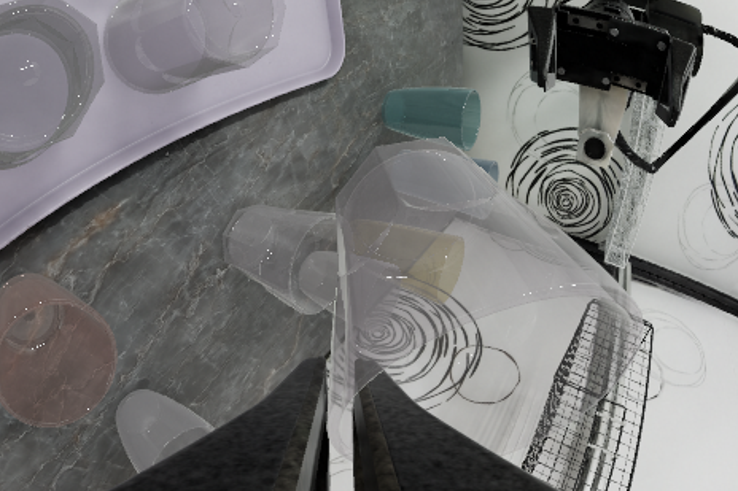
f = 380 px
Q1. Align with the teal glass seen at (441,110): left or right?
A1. Right.

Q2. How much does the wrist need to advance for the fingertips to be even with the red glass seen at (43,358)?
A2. 7.6cm.

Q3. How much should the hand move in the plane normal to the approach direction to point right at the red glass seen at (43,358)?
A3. Left: 19.4cm; down: 5.4cm.

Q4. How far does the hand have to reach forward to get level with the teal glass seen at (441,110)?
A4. 36.4cm.

